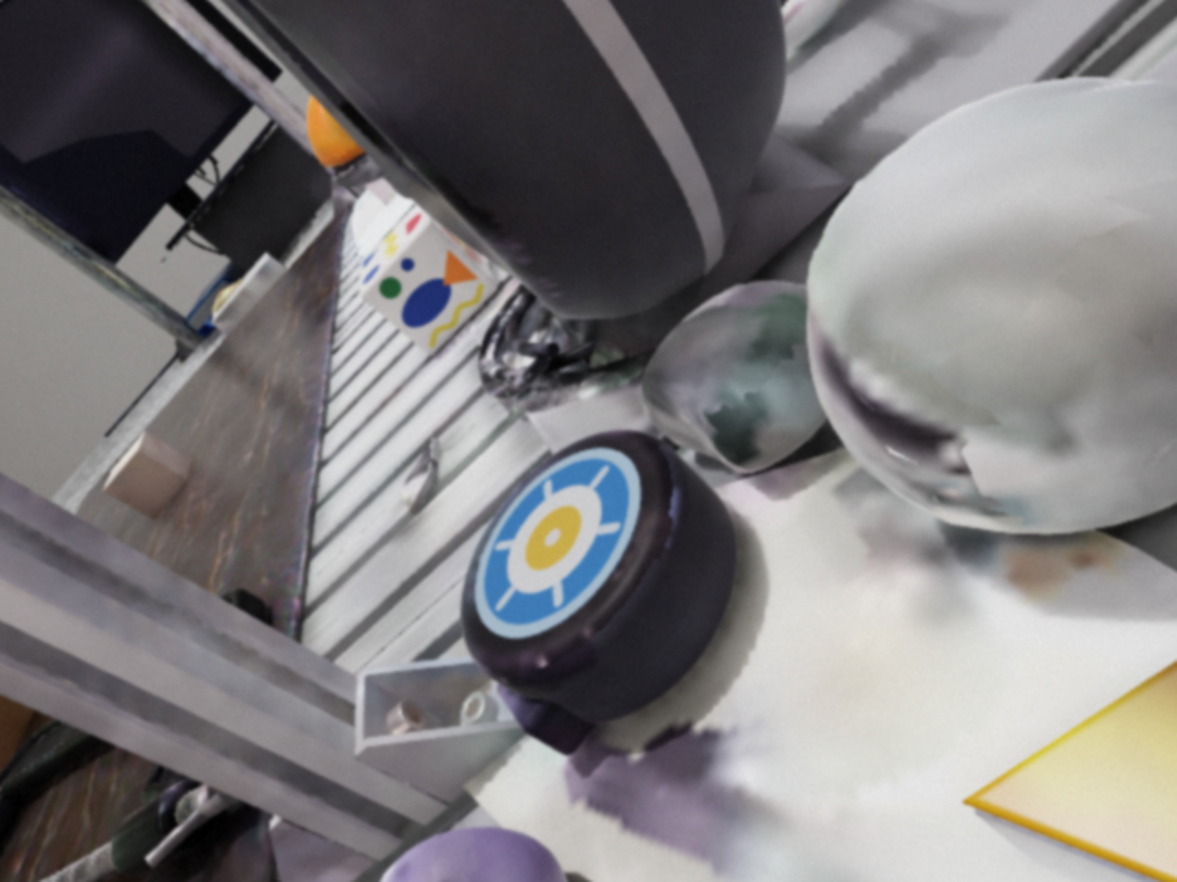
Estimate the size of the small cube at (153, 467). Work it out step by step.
Actual span ≈ 6.6 cm
Endpoints: (129, 505), (168, 445)
Apparent span = √((168 - 129)² + (505 - 445)²) = 72 px
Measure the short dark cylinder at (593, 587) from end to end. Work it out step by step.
Actual span ≈ 6.9 cm
Endpoints: (497, 685), (703, 478)
Apparent span = √((703 - 497)² + (685 - 478)²) = 292 px
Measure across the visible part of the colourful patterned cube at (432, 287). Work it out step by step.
Actual span ≈ 6.9 cm
Endpoints: (383, 241), (467, 319)
Apparent span = √((467 - 383)² + (319 - 241)²) = 115 px
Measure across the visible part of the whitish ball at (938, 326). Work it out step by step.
Actual span ≈ 6.3 cm
Endpoints: (938, 119), (938, 516)
Apparent span = 516 - 119 = 397 px
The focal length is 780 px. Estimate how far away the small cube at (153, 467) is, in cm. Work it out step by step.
Depth = focal length · actual span / apparent span = 780 · 6.6 / 72 = 71.5 cm
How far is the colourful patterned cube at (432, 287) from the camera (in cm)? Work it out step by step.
Depth = focal length · actual span / apparent span = 780 · 6.9 / 115 = 46.8 cm
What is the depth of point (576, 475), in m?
0.205
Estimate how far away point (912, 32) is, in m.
0.275
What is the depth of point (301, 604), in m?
0.368
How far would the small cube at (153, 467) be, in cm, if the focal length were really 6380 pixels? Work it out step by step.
Depth = focal length · actual span / apparent span = 6380 · 6.6 / 72 = 584.8 cm
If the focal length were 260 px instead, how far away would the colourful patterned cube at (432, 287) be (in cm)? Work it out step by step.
Depth = focal length · actual span / apparent span = 260 · 6.9 / 115 = 15.6 cm
